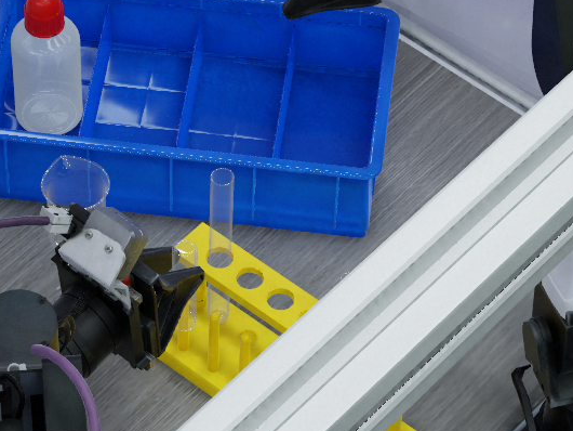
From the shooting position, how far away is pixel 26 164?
2.25 m

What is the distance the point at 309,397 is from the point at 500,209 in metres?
0.12

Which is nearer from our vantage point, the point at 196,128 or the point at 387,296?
the point at 387,296

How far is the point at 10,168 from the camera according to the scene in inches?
88.92

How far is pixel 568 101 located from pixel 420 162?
130.5 centimetres

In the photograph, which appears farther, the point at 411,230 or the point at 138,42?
the point at 138,42

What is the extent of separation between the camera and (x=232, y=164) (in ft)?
7.25

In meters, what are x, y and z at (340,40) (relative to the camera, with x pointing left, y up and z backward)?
(-0.047, 0.154, -2.357)

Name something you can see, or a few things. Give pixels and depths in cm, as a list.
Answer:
- clear glass test tube [183, 252]: 207.4 cm
- white wash bottle [57, 55]: 225.3 cm

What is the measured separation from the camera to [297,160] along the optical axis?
232.0cm

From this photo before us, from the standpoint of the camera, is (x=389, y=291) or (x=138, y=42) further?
(x=138, y=42)

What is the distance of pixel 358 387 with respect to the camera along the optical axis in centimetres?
93.6

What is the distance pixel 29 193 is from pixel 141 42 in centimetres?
19.9

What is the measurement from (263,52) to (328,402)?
146.7 cm

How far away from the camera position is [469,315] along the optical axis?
3.268 ft

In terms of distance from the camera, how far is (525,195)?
997 millimetres

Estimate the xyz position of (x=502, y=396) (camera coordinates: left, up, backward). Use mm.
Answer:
(-176, -148, -2171)

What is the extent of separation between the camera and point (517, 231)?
984 mm
